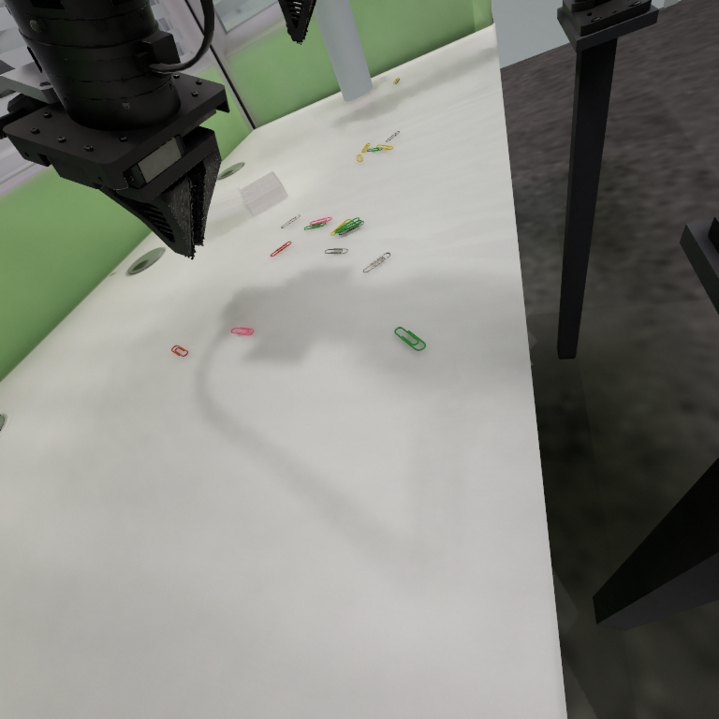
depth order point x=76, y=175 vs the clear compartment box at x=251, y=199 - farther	the clear compartment box at x=251, y=199
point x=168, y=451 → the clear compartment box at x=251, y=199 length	38 centimetres
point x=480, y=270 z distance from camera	23 centimetres
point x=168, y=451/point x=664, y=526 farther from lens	point x=664, y=526
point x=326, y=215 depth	38 centimetres
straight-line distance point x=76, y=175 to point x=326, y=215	24 centimetres
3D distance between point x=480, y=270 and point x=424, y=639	20 centimetres
